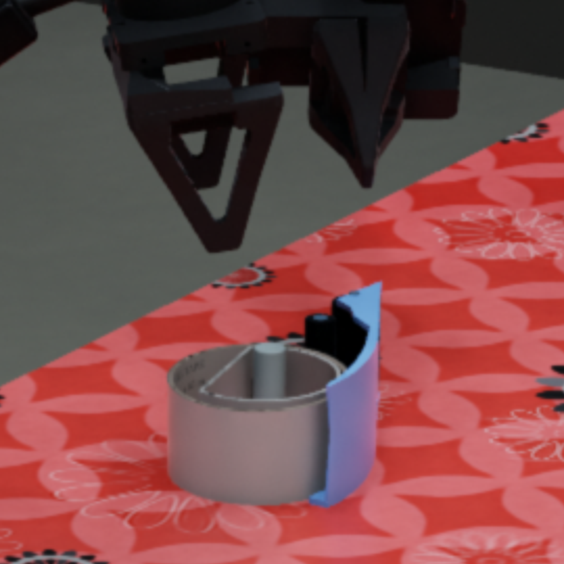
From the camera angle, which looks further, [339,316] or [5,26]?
[339,316]

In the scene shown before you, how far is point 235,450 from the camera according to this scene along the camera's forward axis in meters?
2.299

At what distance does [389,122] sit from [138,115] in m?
0.272

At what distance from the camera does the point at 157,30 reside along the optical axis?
2232 millimetres

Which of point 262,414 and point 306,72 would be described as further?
point 306,72

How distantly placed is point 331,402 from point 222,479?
62mm

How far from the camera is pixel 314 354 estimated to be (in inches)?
92.74

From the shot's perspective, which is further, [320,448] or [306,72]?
[306,72]

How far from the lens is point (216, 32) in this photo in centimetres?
222.3

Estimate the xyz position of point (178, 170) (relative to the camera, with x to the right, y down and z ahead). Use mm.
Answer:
(-45, -48, 2233)

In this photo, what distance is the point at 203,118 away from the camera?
7.307ft

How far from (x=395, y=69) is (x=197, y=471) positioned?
0.235 meters

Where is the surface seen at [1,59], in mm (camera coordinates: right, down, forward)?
(-122, -96, 2247)

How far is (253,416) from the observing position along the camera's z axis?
2.292 m

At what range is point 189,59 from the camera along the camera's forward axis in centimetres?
232.8

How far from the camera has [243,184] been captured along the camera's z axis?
2.244 meters

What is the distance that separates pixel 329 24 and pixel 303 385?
7.17 inches
